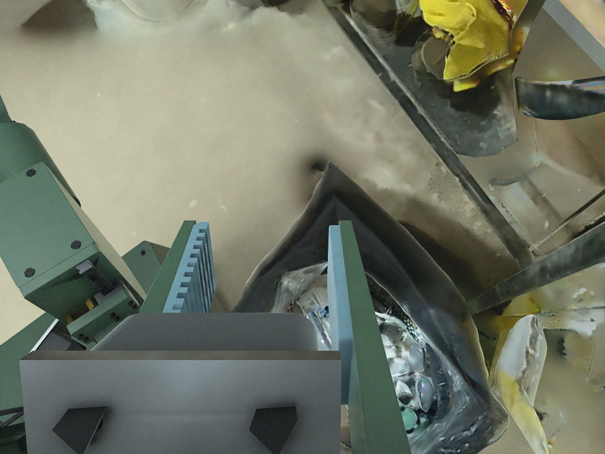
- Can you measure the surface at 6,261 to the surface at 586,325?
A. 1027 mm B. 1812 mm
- A
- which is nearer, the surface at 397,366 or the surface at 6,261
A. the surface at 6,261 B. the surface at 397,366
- A
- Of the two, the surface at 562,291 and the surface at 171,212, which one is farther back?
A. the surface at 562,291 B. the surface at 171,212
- B
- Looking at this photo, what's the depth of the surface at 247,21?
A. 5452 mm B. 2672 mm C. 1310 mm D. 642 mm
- C
